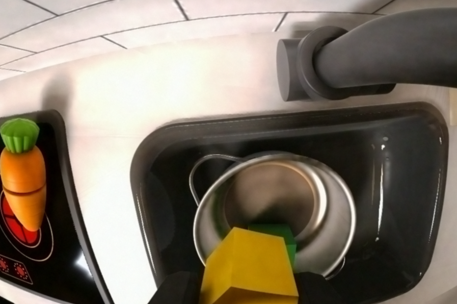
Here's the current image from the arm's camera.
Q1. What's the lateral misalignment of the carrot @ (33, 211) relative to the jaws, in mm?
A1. 152 millimetres left, more or less.

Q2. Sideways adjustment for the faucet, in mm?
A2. 23 millimetres right or so.

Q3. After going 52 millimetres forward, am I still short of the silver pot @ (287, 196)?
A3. yes

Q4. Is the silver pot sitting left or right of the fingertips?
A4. Right, no doubt.

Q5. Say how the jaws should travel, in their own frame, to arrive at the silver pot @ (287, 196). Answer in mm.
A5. Move 40 millimetres right, 13 millimetres down and 126 millimetres forward.

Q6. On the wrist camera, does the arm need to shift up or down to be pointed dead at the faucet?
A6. Head up to aim at the faucet.

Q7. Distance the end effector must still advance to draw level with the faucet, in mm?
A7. That'd be 30 millimetres.

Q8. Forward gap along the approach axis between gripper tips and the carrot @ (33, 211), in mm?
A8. 40 millimetres from the fingertips.

